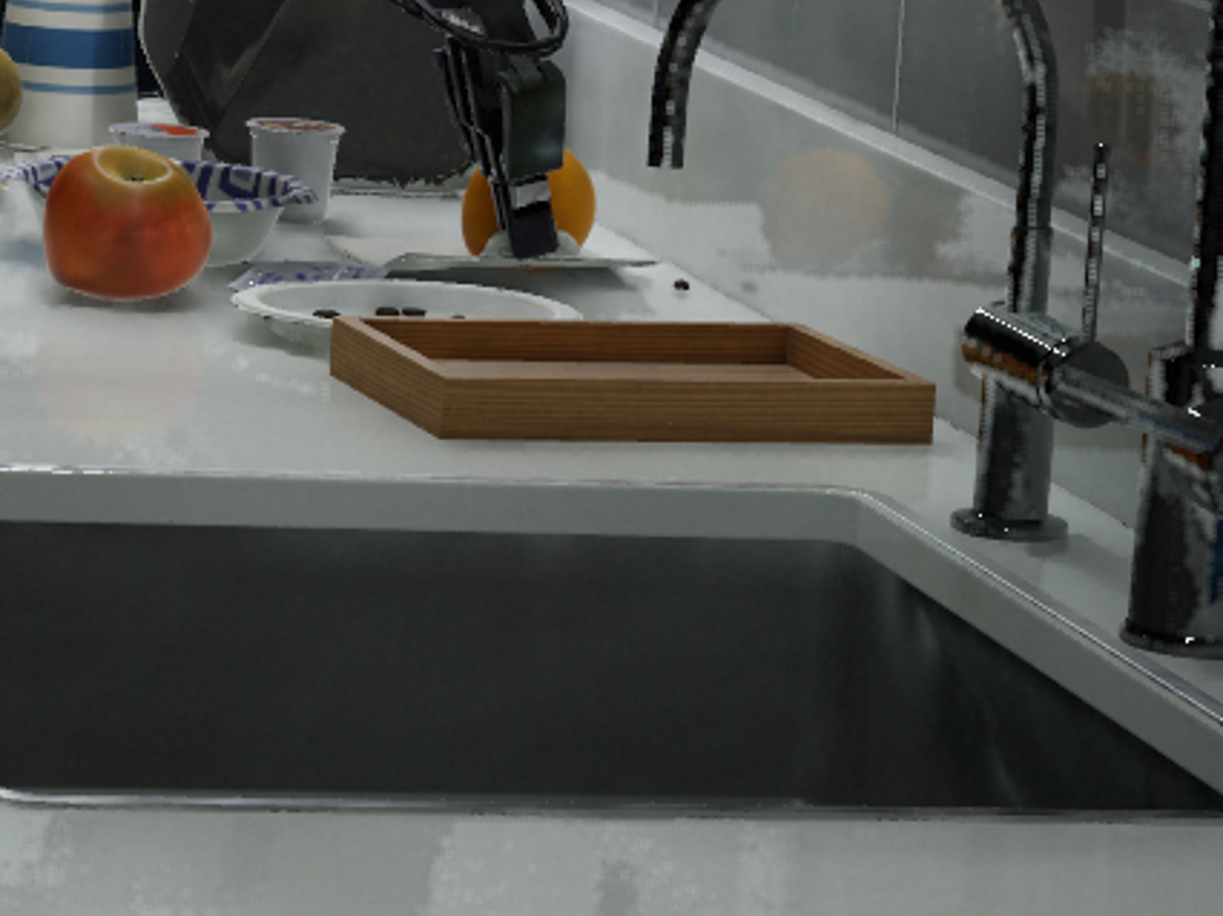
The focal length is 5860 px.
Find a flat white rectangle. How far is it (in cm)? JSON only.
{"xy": [377, 251], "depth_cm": 281.6}
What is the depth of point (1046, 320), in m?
2.155
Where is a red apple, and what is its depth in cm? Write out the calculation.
Position in the image: (147, 202)
Opposite edges: (43, 223), (209, 223)
Apparent size = 209 - 43 = 166 px
Physical size ≈ 7.4 cm
Depth = focal length * physical size / apparent size = 5860 * 7.4 / 166 = 261.2 cm
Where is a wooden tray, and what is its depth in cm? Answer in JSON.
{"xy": [856, 363], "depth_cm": 243.2}
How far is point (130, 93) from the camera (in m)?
3.150
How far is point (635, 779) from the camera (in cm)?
225.9
